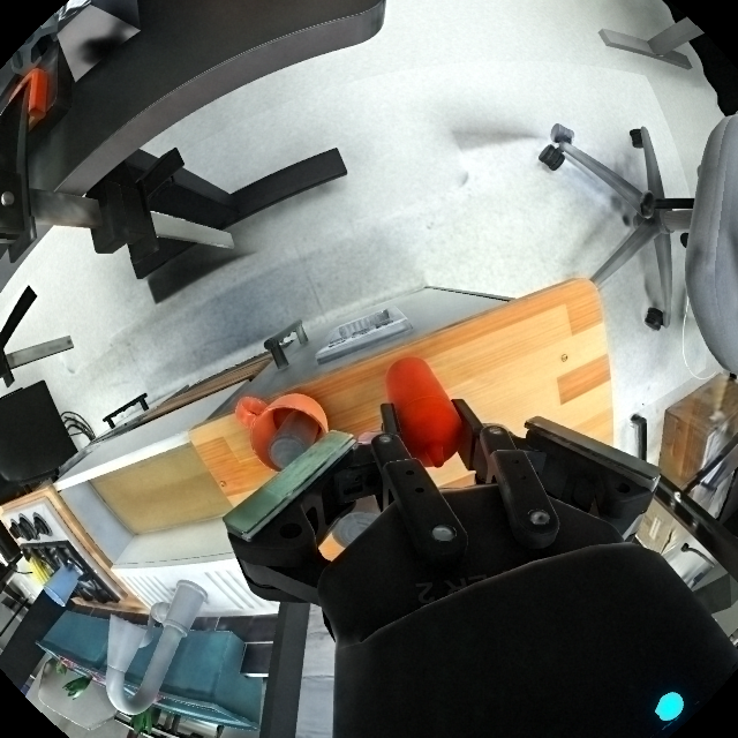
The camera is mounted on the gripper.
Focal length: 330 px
Question: what is distance of the tap spout at (127, 646) to the camera
Answer: About 0.161 m.

Question: Can you tell me whether the faucet at (189, 607) or the drawer at (144, 405) is closer to the camera?
Answer: The faucet.

Question: How far off is the spot at (381, 464) from whoever took this picture?
Answer: About 0.107 m.

